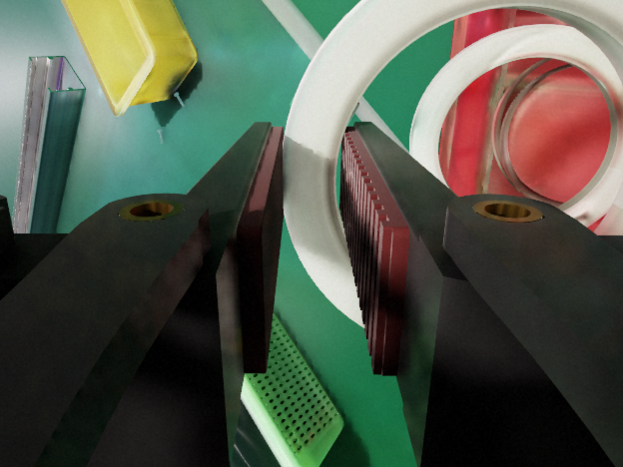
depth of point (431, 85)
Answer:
The camera is 22.9 centimetres from point (431, 85).
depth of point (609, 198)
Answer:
The camera is 23.7 centimetres from point (609, 198).
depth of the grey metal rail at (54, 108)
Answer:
The camera is 58.7 centimetres from the grey metal rail at (54, 108).
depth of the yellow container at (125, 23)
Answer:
The camera is 48.6 centimetres from the yellow container at (125, 23).
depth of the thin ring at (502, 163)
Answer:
The camera is 27.0 centimetres from the thin ring at (502, 163).
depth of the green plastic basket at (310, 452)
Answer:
The camera is 38.8 centimetres from the green plastic basket at (310, 452).
